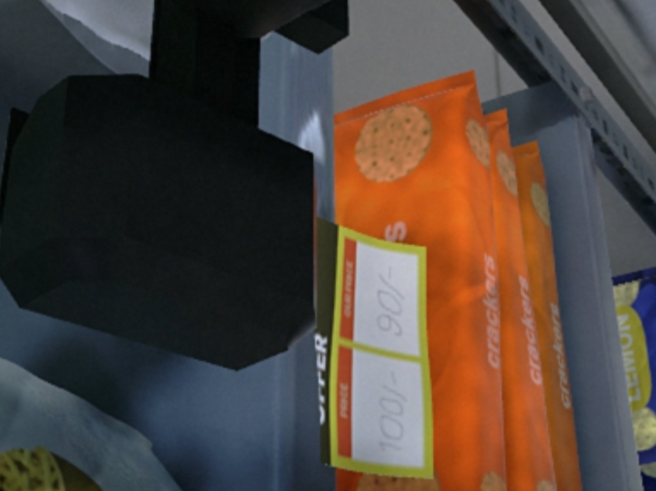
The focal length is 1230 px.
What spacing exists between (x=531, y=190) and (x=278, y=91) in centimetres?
35.9

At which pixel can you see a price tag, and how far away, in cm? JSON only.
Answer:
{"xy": [393, 344], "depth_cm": 50.6}

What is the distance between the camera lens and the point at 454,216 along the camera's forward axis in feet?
2.407

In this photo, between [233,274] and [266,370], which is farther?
[266,370]

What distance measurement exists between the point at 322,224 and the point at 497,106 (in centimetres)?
46.1

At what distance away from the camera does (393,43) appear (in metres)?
1.690

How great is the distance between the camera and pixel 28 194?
223 millimetres

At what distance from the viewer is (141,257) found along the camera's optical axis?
214 mm

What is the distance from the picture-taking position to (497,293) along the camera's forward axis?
74.5cm

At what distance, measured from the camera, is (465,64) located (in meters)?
1.606

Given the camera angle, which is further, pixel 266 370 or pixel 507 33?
pixel 507 33

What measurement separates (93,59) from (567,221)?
0.392 m

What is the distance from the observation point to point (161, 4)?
26.4 cm

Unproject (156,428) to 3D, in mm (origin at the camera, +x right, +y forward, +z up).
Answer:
(-67, 485, -71)

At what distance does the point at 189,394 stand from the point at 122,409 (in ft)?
0.111

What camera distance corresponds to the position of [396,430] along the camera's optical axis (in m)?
0.491

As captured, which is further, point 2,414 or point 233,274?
point 2,414

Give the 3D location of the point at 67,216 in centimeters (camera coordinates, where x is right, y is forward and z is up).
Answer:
(-4.5, 21.3, 0.5)
